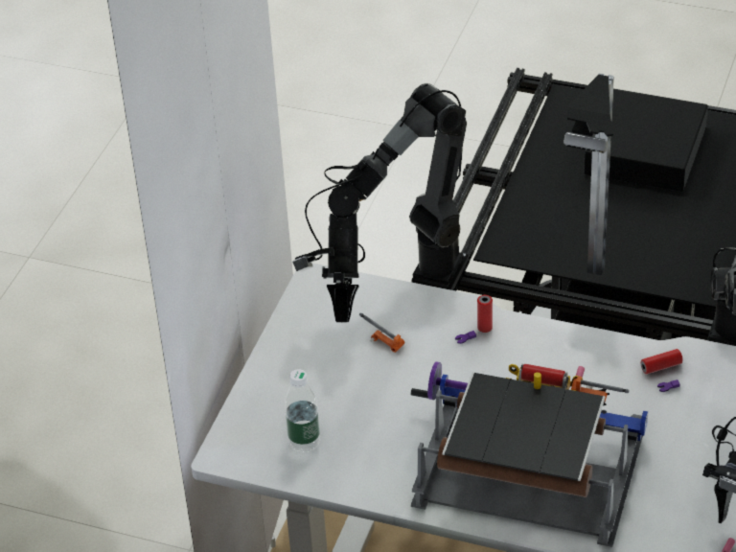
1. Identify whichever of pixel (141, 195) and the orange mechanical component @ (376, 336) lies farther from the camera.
orange mechanical component @ (376, 336)
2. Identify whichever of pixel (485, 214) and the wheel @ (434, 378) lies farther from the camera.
pixel (485, 214)
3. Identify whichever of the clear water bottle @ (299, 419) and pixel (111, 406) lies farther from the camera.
pixel (111, 406)
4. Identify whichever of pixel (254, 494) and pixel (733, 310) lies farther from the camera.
pixel (254, 494)
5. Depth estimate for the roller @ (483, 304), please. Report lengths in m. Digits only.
3.85
